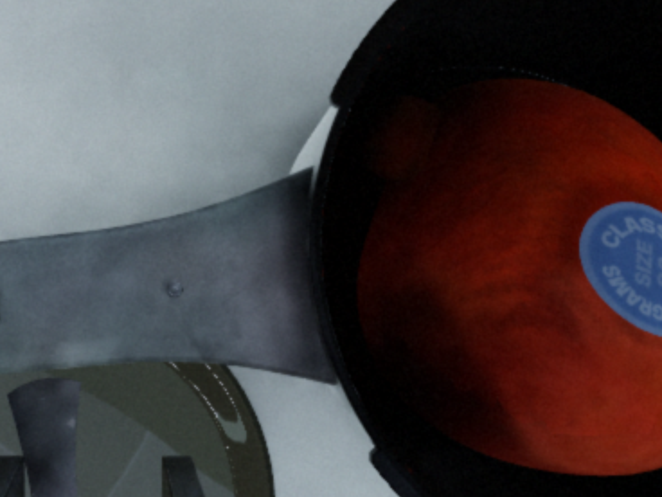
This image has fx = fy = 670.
Based on this photo, what's the distance between the red fruit at (616, 341) and the spot at pixel (238, 251) in inches? Tell me briefly.
Answer: Just about 2.3 in.
Need depth of the spot at pixel (168, 200) from the camera. (in inches) Tell me briefly.
Answer: The spot at pixel (168, 200) sits about 7.3 in away.
Measure how far the spot at pixel (344, 440) and the spot at pixel (290, 47) are from each other. (in inches) Tell me briefly.
Answer: Roughly 4.4 in.
Am I right that the red fruit at (616, 341) is closer to the camera than the spot at pixel (344, 440), or not? Yes or no?
Answer: yes
how far away is the spot at pixel (454, 281) from the camera in this shot
(in inches) Tell me briefly.
Answer: The spot at pixel (454, 281) sits about 4.8 in away.
how far away is the spot at pixel (238, 251) from the camera in this shot
(in inches) Tell me briefly.
Answer: About 4.6 in.
Tell me how far into the scene the spot at pixel (463, 76) sits, measured from the camera. (in inches) Tell me briefly.
Answer: Close to 7.8 in.
What distance separates the spot at pixel (301, 49) from the camera in inches? Tell me briefly.
Answer: Estimated at 8.0 in.
